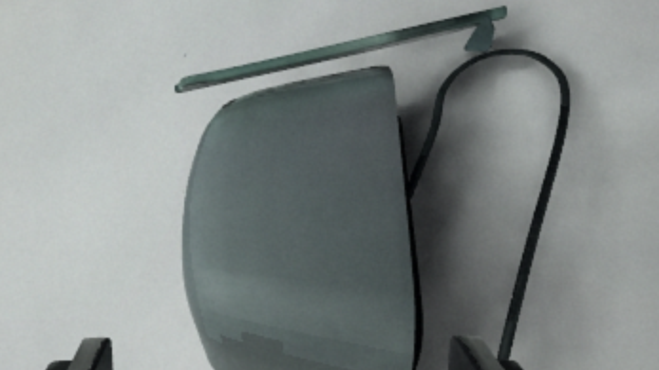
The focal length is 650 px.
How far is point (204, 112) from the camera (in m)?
0.45
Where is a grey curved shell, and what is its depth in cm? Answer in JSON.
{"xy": [270, 196], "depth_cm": 26.8}
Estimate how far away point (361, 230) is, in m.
0.26
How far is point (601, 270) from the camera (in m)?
0.29
